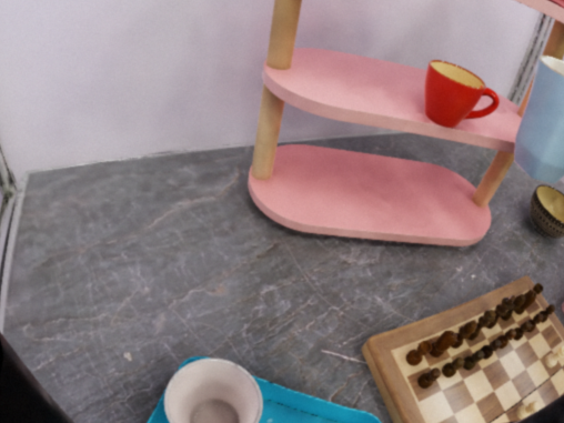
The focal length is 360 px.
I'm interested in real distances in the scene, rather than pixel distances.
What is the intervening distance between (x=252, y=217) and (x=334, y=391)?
0.832ft

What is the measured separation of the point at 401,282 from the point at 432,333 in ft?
0.304

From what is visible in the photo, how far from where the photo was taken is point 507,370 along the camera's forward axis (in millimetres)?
333

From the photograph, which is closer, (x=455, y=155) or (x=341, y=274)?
(x=341, y=274)

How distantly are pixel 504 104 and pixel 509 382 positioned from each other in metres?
0.375

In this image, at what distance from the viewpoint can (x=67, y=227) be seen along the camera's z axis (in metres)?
0.422

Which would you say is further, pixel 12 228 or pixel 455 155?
pixel 455 155

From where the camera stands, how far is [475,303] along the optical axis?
0.400 m

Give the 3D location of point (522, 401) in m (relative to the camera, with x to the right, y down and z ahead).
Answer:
(0.269, 0.218, 0.304)

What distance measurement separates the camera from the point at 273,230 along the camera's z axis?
0.479 m

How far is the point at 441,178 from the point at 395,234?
0.601 ft

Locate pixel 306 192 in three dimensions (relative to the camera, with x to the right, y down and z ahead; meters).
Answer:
(0.035, -0.026, 0.498)

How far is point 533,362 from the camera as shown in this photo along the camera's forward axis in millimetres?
340

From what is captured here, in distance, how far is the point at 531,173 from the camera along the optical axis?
1.013ft

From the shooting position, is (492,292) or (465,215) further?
(465,215)

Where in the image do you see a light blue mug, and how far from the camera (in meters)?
(550,128), 0.266 meters

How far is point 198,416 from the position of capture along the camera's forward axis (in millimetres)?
288

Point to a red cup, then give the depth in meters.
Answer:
[442, 92], 0.317 meters

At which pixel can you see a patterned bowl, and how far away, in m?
(546, 215), 0.506 m

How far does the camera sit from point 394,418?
1.016 ft

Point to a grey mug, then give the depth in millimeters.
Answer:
(210, 391), 289 millimeters
